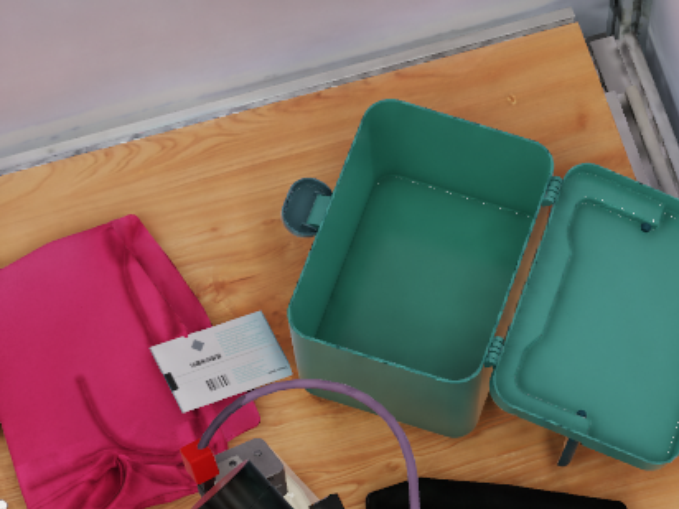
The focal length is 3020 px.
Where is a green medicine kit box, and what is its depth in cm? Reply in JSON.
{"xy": [439, 252], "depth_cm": 244.8}
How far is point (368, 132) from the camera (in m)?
2.384
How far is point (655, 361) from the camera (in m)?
2.340
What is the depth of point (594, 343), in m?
2.332
